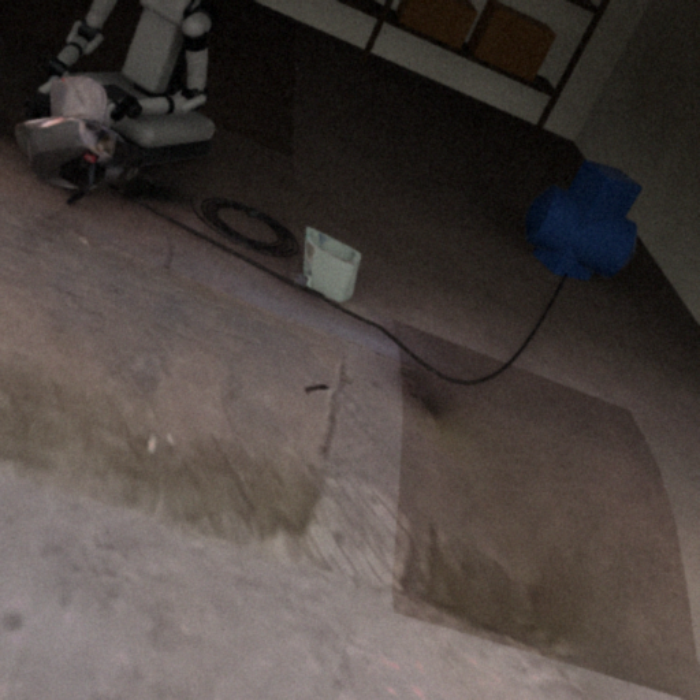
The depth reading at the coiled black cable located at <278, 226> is 4.43 m.
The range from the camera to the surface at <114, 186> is 4.06 m.
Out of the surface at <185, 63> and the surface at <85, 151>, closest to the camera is the surface at <85, 151>.
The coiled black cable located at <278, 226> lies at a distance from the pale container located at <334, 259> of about 0.54 m.
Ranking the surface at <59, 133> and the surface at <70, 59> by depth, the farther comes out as the surface at <70, 59>.
